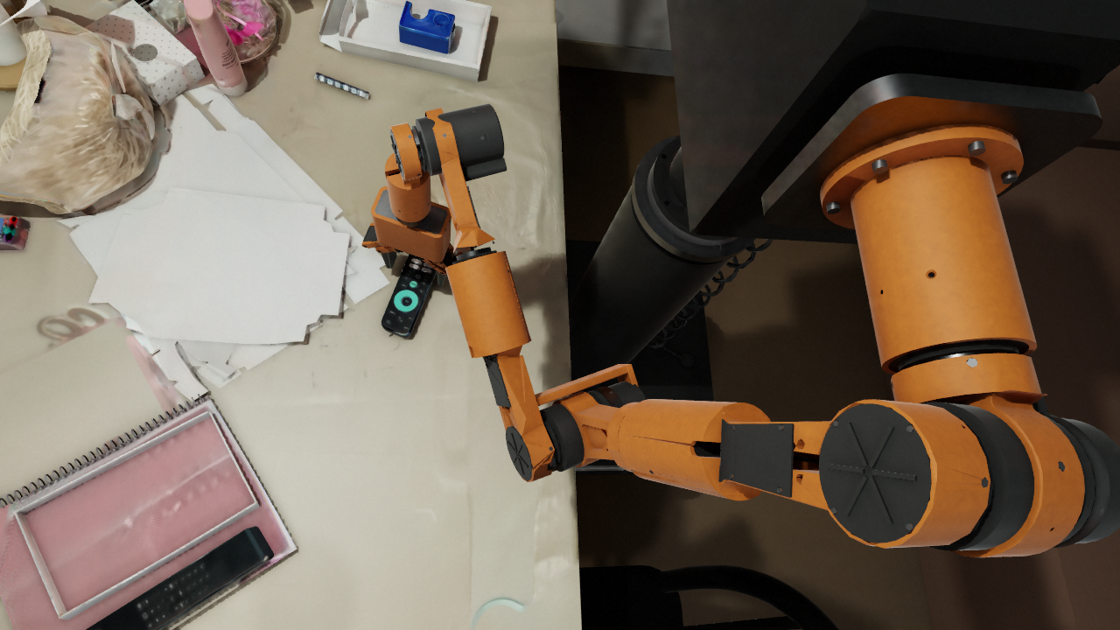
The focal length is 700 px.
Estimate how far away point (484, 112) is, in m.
0.65
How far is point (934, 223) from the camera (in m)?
0.40
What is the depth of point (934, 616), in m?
1.69
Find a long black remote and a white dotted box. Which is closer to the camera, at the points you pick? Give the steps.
Long black remote: at (197, 588), depth ≈ 79.3 cm
White dotted box: at (129, 25), depth ≈ 99.6 cm
Depths: 79.3 < 99.6
Closer: long black remote
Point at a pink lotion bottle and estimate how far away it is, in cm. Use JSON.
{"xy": [220, 55], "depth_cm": 94.8}
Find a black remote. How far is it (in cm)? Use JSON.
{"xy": [411, 281], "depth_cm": 96.8}
